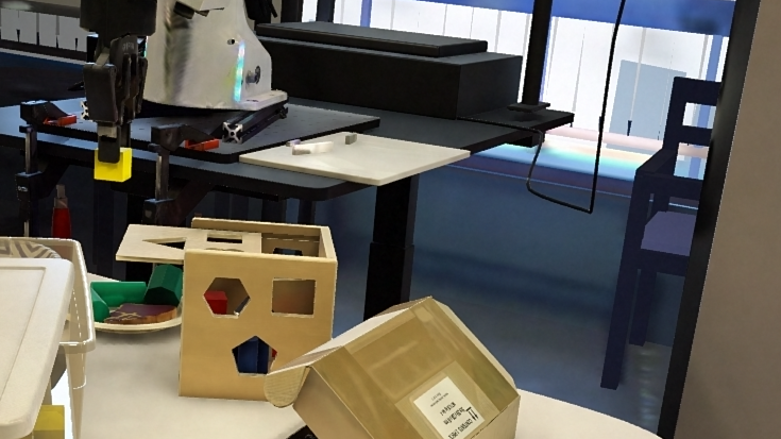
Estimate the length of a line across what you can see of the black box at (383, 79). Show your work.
Real size ≈ 9.4 cm
Edge pixels: (381, 110), (386, 52)
Size in pixels = sqrt((386 - 381)^2 + (110 - 52)^2) = 58 px
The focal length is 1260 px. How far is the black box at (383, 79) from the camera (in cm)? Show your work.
Depth = focal length * real size / size in pixels = 1260 * 9.4 / 58 = 204.2 cm
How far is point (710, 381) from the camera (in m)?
2.28
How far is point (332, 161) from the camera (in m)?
1.55
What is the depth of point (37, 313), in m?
0.97
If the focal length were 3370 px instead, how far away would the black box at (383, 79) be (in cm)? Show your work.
Depth = focal length * real size / size in pixels = 3370 * 9.4 / 58 = 546.2 cm
